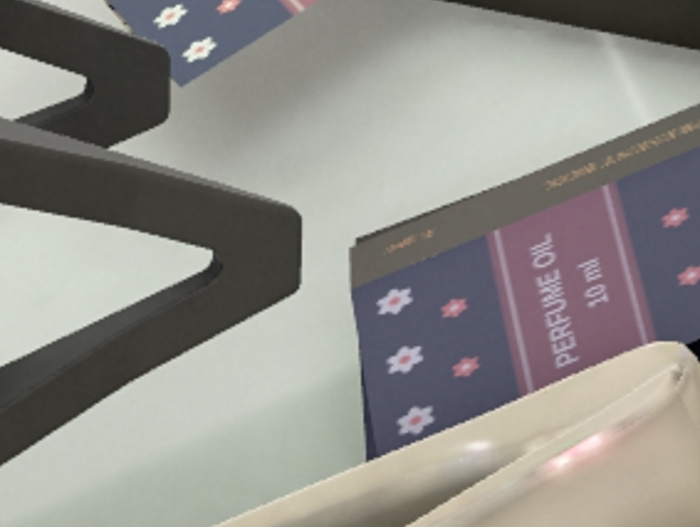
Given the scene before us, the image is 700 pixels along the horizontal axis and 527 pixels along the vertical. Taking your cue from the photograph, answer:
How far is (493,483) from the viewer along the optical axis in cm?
78.2

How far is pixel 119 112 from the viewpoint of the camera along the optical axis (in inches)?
30.45

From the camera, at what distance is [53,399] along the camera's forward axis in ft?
2.216

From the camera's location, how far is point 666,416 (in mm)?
783

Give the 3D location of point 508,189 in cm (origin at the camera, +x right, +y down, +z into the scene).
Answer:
(3.3, -1.6, 88.4)

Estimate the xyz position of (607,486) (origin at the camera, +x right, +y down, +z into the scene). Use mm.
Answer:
(48, 42, 784)

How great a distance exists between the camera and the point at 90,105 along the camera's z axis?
2.530ft

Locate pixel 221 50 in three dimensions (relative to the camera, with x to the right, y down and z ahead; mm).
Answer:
(-30, -49, 960)

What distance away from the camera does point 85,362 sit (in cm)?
67.7

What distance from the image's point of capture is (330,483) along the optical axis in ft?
2.664

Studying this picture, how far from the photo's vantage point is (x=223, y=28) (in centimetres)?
96.7

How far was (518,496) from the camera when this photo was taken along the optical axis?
30.70 inches
